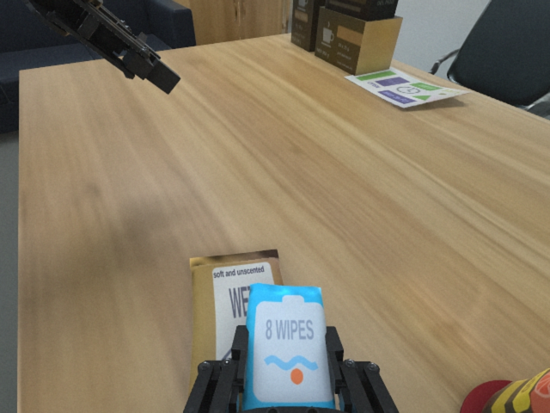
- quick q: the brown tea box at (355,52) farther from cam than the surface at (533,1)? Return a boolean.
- False
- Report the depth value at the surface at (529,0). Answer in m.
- Somewhere near 1.170 m.
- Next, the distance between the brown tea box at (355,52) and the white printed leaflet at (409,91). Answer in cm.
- About 13.7 cm, straight-line.
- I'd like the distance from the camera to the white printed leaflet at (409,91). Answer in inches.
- Close to 22.6 in.
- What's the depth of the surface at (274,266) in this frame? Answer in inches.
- Looks like 9.6 in.
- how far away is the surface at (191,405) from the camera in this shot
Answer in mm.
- Approximately 122 mm.
